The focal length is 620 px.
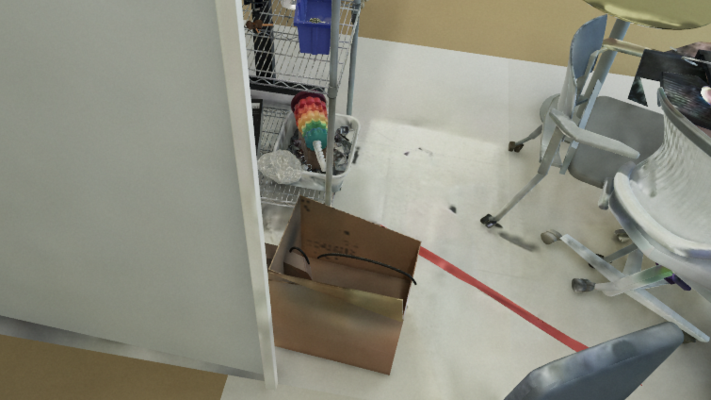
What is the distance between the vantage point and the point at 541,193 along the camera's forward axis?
273.6 cm

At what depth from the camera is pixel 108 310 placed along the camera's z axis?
1.99m

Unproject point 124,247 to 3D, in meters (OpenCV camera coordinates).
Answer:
(-0.626, 0.129, 1.692)

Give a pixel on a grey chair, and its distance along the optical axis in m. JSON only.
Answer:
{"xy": [617, 126], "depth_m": 2.387}

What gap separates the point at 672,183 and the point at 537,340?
0.72m

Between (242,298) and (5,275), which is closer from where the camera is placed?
(242,298)

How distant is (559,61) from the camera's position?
133.93 inches

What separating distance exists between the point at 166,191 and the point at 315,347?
2.870ft

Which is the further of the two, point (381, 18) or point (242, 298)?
point (381, 18)

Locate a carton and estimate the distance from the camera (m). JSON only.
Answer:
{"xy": [343, 269], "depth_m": 2.219}

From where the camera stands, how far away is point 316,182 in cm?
245.0

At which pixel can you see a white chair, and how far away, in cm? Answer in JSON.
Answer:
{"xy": [660, 191], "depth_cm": 195.6}

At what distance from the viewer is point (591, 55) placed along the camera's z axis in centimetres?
237.1

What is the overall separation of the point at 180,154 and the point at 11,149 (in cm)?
44.4

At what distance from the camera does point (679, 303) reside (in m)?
2.40

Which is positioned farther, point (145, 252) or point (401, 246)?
point (401, 246)

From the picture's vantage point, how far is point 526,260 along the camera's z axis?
2.49m

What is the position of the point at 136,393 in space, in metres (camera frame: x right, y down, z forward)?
(-0.713, 0.629, 2.027)

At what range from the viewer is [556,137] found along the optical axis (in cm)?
214.9

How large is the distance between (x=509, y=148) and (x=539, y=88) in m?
0.55
